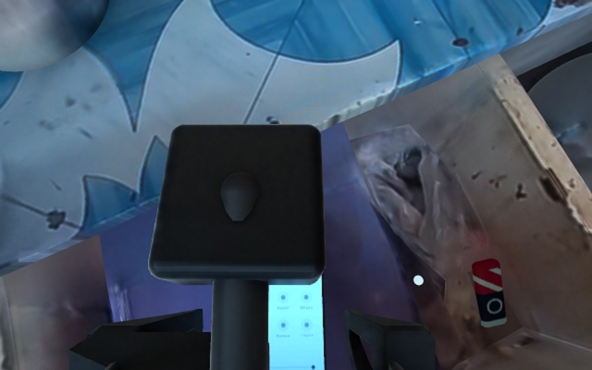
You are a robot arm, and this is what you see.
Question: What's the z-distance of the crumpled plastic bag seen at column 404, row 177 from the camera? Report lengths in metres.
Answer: 0.253 m

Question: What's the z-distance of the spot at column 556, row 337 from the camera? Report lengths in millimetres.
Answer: 242 mm

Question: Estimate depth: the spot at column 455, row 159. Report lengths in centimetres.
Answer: 27.0 cm

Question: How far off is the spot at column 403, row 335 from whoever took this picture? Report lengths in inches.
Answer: 4.7 in

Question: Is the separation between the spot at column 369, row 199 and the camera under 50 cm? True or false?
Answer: True

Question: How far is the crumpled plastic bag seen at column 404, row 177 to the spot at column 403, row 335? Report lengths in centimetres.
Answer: 15.5 cm

